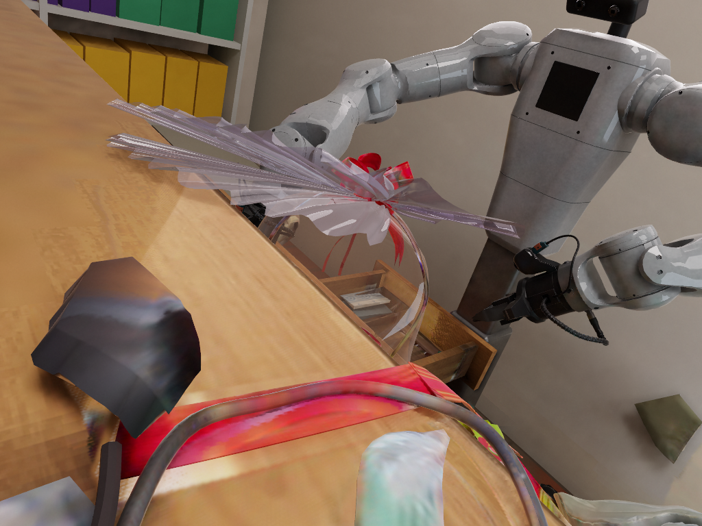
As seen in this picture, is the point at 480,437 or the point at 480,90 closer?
the point at 480,437

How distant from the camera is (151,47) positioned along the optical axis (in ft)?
7.309

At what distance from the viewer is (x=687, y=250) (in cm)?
60.1

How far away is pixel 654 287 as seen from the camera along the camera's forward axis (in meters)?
0.615

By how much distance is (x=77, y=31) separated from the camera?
7.006 feet

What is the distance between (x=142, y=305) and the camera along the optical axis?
0.699ft

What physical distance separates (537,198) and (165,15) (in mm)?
1865

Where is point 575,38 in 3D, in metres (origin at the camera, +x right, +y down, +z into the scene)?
(0.392, -0.392, 0.842)

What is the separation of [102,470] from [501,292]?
972mm

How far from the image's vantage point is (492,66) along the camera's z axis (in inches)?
38.72

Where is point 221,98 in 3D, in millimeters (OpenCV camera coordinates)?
(-644, -818, 2390)

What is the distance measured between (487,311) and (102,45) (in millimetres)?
2032

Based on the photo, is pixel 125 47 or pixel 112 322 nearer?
pixel 112 322

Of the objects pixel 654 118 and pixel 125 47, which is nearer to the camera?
pixel 654 118

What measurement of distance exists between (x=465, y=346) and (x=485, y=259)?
0.200 metres

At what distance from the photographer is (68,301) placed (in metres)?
0.209

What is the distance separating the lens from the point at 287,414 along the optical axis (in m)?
0.214

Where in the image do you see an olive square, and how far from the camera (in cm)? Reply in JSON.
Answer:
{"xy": [665, 423], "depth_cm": 130.5}
